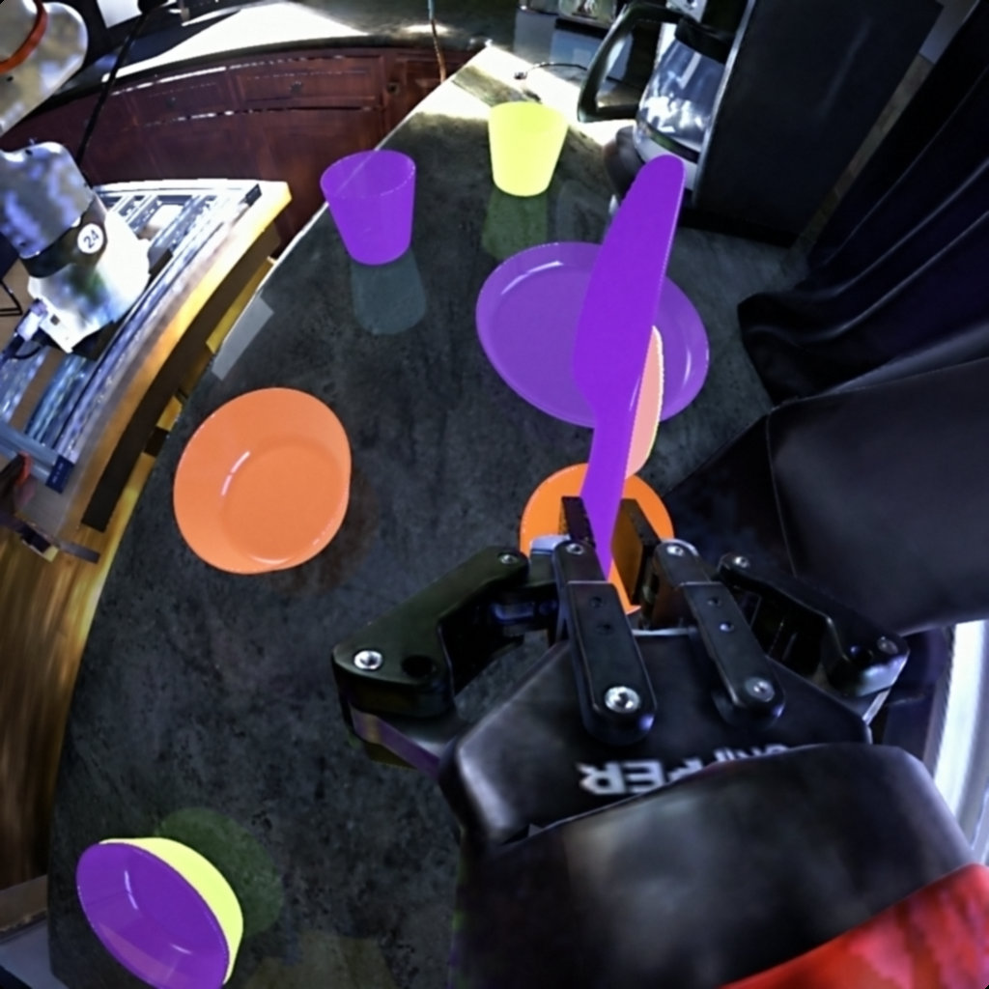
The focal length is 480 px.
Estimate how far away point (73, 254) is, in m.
0.332
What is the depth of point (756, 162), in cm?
33.5
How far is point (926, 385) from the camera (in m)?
0.186
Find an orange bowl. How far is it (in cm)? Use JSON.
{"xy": [263, 485], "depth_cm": 30.5}
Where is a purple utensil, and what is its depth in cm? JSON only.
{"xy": [604, 329], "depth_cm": 13.0}
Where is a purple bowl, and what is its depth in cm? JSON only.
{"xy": [155, 910], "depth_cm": 18.7}
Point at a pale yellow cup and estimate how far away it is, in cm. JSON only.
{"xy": [516, 135], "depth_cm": 34.7}
